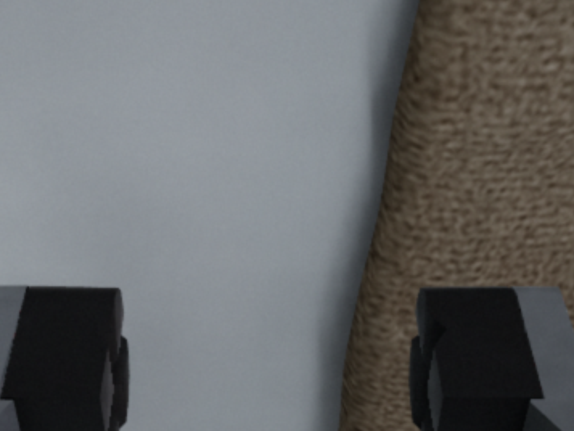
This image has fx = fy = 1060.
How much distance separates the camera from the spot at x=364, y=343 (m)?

0.233 m.

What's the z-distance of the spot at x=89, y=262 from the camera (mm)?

231 mm.

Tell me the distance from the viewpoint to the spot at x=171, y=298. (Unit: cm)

23.9 cm.

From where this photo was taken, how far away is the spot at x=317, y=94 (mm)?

203 mm.

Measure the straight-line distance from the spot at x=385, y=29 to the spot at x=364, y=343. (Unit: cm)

7.3 cm.

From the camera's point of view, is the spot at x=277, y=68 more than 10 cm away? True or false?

True.

